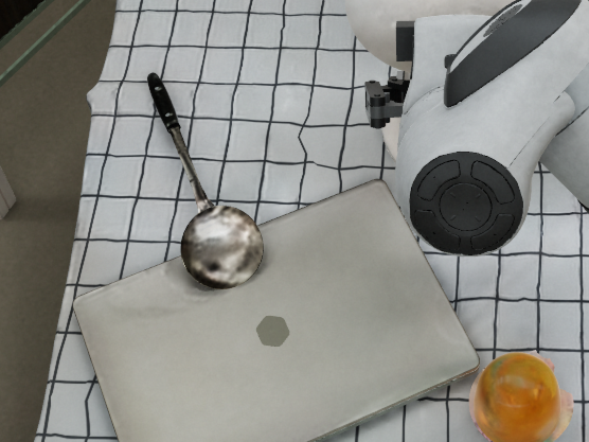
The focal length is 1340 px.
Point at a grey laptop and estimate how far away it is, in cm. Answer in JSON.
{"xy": [210, 384], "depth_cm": 112.9}
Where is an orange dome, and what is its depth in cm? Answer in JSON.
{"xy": [522, 387], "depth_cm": 108.0}
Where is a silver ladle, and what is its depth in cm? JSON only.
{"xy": [227, 237], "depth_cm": 119.7}
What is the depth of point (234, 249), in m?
1.20
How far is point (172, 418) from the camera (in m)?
1.11
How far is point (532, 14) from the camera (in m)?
0.83
